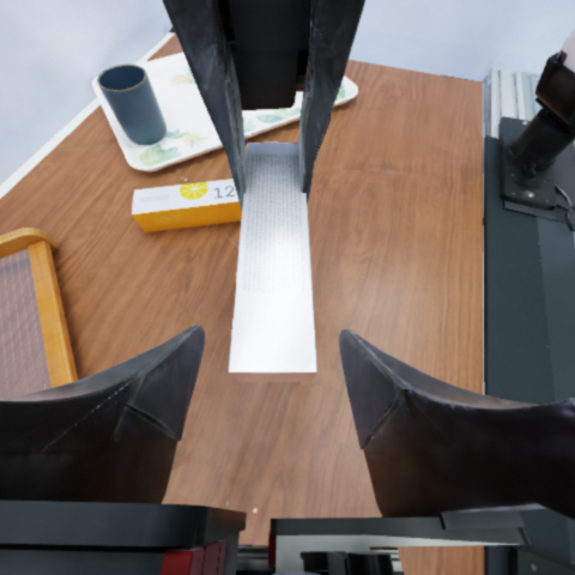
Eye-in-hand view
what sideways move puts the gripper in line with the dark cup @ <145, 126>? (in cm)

Left: 20.4 cm.

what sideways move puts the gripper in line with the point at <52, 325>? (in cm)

Left: 23.9 cm.

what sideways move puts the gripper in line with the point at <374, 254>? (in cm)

Right: 13.6 cm.

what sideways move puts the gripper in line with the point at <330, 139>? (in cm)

Right: 9.5 cm.

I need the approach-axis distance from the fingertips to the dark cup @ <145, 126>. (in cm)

38.6 cm.

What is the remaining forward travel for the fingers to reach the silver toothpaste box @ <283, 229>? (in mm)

54 mm.

